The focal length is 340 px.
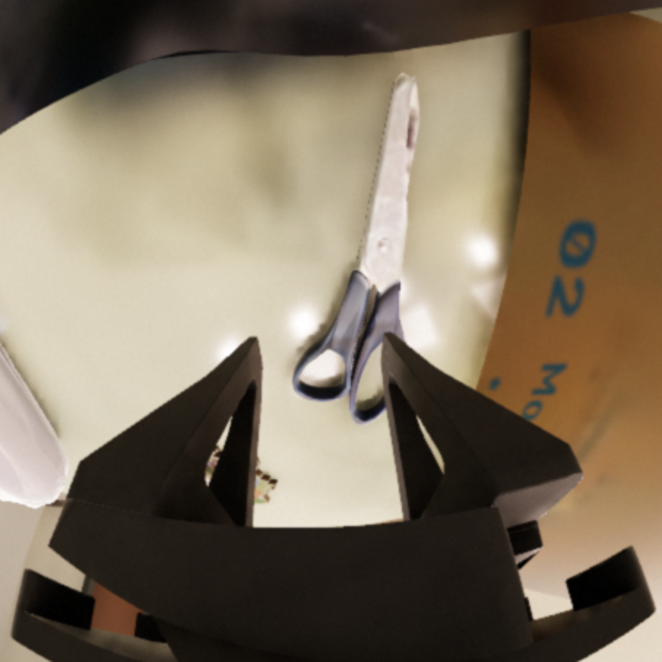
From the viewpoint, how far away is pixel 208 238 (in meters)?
0.137

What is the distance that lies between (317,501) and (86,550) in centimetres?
29.4

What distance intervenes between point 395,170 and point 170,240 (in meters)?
0.101

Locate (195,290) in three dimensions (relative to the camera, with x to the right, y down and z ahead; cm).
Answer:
(-6.5, -1.9, 15.3)

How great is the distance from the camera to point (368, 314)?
6.40 inches

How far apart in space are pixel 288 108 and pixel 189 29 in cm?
5.1

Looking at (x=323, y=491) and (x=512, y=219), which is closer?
(x=512, y=219)

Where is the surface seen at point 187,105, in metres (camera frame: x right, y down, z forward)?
(-0.055, -0.086, 0.102)

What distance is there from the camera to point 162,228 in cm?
13.3

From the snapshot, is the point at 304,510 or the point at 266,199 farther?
the point at 304,510

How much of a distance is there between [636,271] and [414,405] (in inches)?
4.26

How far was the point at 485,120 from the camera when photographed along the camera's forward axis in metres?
0.105

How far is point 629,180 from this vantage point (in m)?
0.081

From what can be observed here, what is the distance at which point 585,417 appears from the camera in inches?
5.21

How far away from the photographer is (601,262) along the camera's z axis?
0.101 meters

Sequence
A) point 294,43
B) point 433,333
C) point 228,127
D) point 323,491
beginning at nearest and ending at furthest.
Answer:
point 294,43 → point 228,127 → point 433,333 → point 323,491

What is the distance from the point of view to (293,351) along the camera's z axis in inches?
6.96
